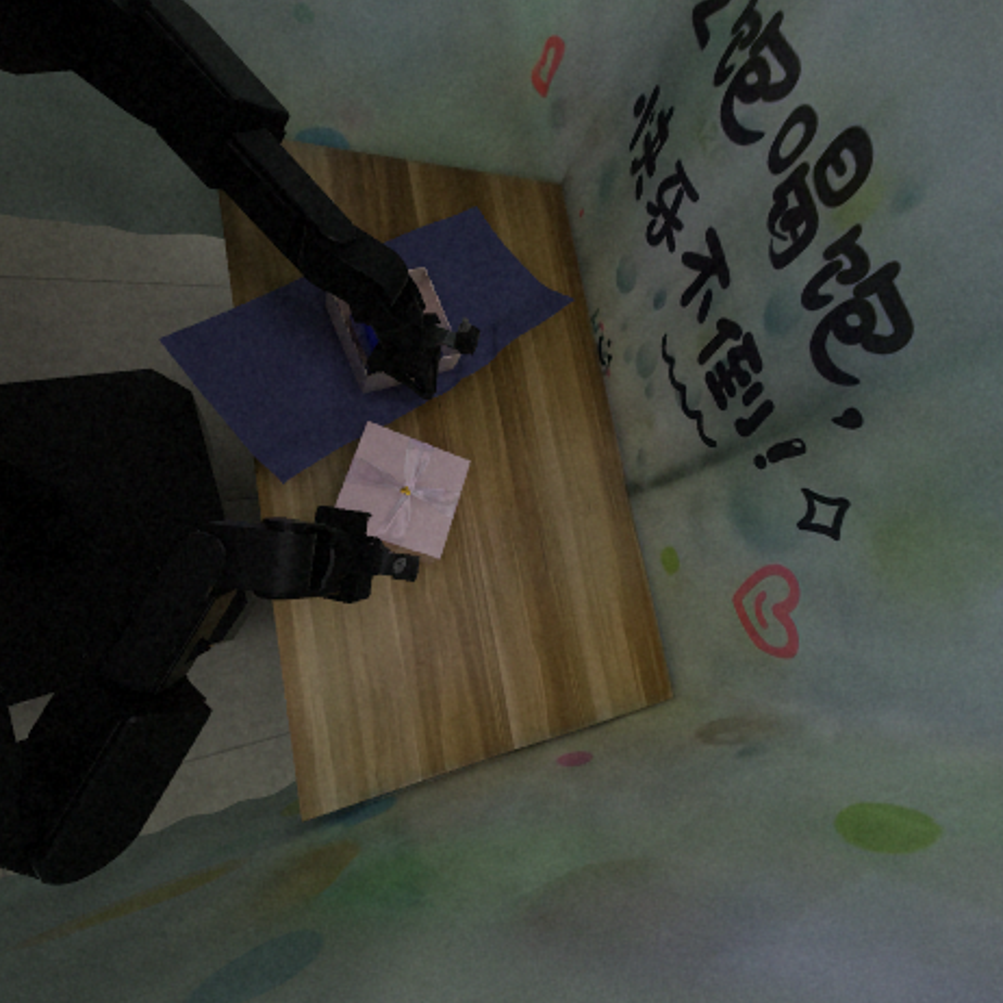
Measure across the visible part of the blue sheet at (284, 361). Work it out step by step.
True size ≈ 26.2 cm
Endpoints: (238, 306), (351, 441)
Apparent size = sqrt((351 - 238)^2 + (441 - 306)^2) = 176 px
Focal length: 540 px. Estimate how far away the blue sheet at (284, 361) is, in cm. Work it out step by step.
Distance = focal length * true size / apparent size = 540 * 26.2 / 176 = 80.4 cm
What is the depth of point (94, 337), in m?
1.342
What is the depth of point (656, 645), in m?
0.952
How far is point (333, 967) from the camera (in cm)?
39.3
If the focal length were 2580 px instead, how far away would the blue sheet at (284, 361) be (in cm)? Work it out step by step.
Distance = focal length * true size / apparent size = 2580 * 26.2 / 176 = 384.1 cm
